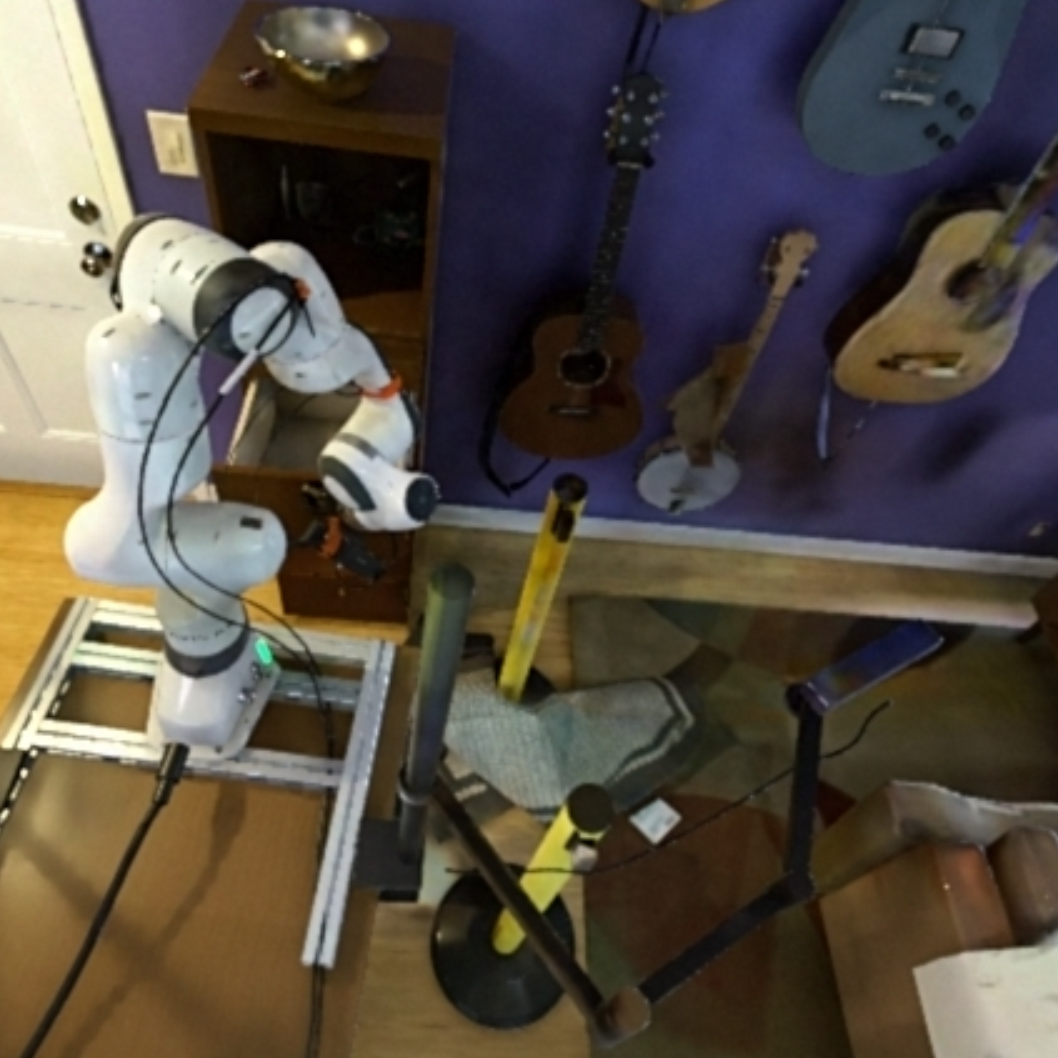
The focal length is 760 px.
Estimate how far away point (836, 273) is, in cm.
177.3
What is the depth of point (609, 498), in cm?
244.7
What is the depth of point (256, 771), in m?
1.12
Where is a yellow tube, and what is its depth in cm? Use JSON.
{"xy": [561, 501], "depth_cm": 133.9}
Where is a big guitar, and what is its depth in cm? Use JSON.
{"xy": [999, 251], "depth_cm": 149.2}
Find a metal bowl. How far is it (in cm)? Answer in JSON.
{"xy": [333, 58], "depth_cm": 119.9}
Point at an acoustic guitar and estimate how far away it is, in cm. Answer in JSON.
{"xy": [589, 403], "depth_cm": 187.4}
